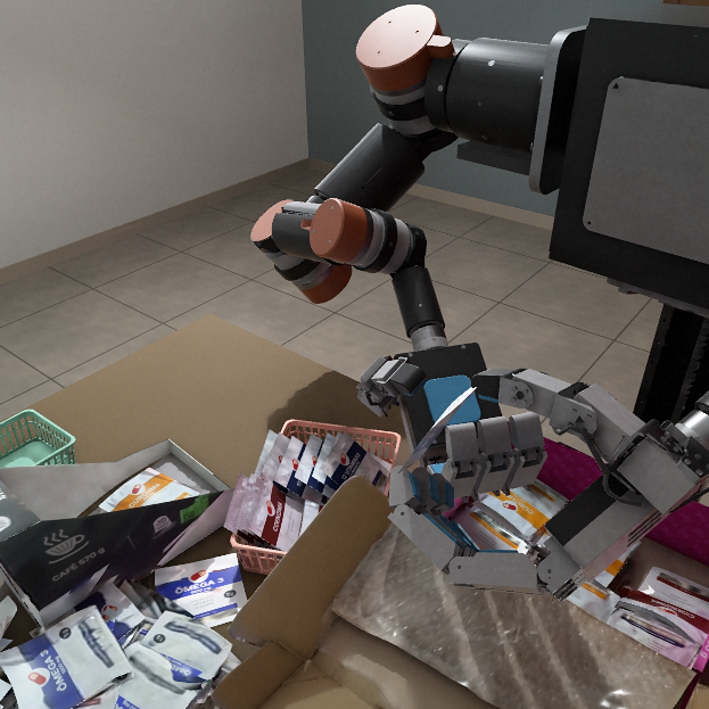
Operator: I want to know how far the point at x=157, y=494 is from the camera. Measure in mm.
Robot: approx. 847 mm
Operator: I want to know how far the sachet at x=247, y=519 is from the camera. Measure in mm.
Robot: approx. 767 mm
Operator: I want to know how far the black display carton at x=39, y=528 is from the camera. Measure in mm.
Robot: approx. 648 mm
